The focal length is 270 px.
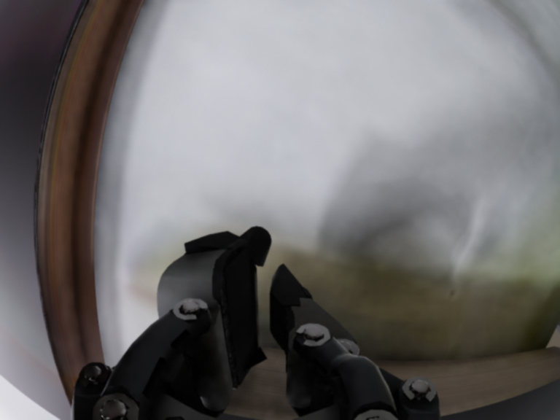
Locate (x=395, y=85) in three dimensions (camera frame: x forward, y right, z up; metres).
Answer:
(0.130, 0.066, 0.071)

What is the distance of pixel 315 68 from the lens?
0.130m

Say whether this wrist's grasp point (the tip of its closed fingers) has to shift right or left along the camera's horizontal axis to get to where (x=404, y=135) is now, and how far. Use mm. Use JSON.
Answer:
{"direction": "right", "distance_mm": 74}

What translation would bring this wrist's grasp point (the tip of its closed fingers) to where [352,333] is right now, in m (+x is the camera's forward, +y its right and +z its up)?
(0.029, 0.049, -0.044)

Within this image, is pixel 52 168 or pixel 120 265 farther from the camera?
pixel 120 265

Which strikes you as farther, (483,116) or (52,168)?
(483,116)

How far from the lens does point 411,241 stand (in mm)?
141

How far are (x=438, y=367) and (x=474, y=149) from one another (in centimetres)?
14.7

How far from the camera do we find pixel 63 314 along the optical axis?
0.124m

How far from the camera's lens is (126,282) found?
145mm

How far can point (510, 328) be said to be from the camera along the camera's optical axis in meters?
0.149

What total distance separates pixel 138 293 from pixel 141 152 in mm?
86

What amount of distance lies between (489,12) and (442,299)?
22.1cm

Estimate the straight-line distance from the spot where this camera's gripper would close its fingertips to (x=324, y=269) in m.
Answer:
0.038

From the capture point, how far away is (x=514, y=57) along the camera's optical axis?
0.124 metres

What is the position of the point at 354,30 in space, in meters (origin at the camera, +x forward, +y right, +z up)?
(0.127, 0.043, 0.104)

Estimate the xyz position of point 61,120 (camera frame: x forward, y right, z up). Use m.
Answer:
(0.105, -0.119, 0.049)

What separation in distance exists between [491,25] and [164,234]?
0.275 meters

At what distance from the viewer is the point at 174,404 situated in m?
0.039

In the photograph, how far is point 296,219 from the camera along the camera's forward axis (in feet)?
0.458

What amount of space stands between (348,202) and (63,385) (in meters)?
0.235

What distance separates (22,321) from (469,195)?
12.21 inches

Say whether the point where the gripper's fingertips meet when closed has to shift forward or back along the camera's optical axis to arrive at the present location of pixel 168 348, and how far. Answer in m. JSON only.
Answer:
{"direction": "back", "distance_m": 0.071}

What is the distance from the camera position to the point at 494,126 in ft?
0.431

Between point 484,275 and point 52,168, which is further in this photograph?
point 484,275
